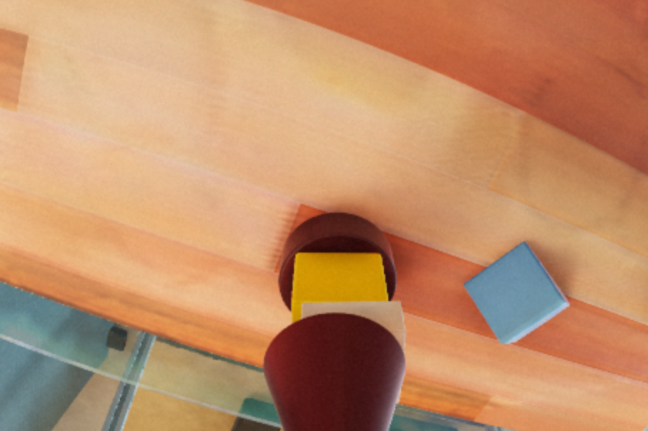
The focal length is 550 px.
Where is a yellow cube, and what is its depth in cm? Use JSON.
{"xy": [338, 271], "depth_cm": 17.1}
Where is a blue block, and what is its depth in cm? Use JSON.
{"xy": [505, 291], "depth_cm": 19.9}
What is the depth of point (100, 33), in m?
0.160
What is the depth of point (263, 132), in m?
0.179
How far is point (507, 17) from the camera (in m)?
0.157
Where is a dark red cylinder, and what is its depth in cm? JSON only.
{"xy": [334, 233], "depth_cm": 17.9}
